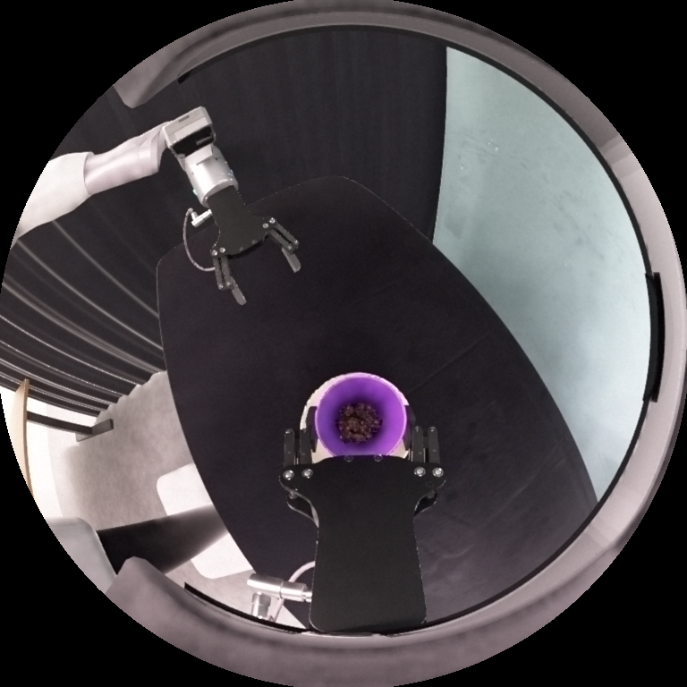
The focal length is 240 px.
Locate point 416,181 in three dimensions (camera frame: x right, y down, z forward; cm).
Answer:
(24.7, -54.9, 65.4)

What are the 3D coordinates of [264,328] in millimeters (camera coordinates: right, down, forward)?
(-136, -25, 394)

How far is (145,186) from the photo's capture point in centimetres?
40.7

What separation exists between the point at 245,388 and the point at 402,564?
344 millimetres

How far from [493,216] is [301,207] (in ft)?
1.756

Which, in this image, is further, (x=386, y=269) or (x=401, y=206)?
(x=401, y=206)

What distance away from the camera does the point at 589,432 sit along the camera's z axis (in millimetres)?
439

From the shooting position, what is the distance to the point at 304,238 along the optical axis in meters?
0.471

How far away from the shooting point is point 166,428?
3.331ft

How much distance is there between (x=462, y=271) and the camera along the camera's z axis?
77.7cm

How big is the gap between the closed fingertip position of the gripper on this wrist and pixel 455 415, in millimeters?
222

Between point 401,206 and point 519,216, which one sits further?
point 401,206

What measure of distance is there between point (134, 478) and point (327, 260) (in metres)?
1.644

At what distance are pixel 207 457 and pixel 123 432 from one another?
142.3 cm

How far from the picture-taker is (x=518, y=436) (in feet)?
0.993

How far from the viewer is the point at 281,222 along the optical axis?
497mm

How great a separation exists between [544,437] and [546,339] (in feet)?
1.353

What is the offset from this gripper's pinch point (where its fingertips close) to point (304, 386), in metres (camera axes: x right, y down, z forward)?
(-0.072, 0.010, 0.174)

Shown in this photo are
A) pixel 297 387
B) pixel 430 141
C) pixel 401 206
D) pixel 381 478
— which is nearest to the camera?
pixel 381 478

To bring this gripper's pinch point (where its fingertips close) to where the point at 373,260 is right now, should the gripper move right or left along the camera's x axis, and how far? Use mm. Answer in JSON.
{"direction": "right", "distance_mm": 44}

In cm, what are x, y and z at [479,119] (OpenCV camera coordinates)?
(33.7, -55.4, 33.2)

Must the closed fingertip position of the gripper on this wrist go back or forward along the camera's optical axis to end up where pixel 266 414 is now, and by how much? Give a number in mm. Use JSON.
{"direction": "forward", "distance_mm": 160}

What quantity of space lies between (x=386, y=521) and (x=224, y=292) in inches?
18.35

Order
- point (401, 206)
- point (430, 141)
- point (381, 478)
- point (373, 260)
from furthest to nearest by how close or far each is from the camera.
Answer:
point (401, 206)
point (430, 141)
point (373, 260)
point (381, 478)

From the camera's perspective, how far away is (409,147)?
55.1 cm

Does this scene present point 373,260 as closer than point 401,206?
Yes

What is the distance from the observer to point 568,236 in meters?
0.342
